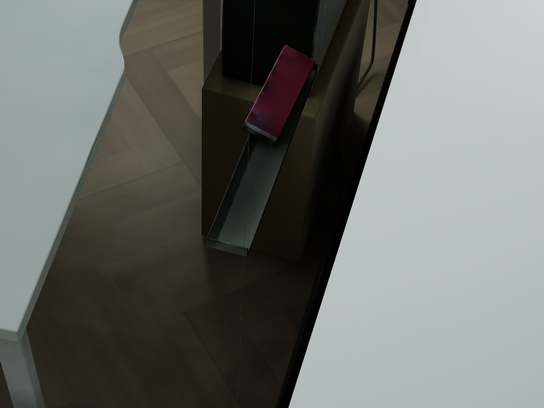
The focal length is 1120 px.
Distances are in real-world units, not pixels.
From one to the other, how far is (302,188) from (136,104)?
2.003ft

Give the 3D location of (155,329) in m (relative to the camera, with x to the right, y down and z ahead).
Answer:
(-0.231, 0.250, 2.231)

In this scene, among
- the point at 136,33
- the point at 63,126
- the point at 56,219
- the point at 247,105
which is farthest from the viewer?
the point at 136,33

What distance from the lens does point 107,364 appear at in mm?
2178

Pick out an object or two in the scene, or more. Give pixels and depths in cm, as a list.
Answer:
- magenta rectangular block [291,65]: 138.6 cm

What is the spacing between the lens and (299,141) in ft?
6.778

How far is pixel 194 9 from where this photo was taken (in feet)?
9.218

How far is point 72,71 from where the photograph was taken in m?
1.654

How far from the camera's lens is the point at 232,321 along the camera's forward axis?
2.250 m

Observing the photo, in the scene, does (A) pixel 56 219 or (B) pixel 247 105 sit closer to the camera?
(A) pixel 56 219

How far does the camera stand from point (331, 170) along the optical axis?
97.72 inches

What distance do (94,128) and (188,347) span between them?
74.0cm

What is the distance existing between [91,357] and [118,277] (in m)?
0.192

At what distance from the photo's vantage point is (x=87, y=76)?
1649 mm

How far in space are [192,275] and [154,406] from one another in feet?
1.012

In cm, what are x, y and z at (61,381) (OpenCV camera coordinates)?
(-40.3, 34.0, 215.0)

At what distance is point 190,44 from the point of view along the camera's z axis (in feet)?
8.968

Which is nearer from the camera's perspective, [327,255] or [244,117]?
[244,117]
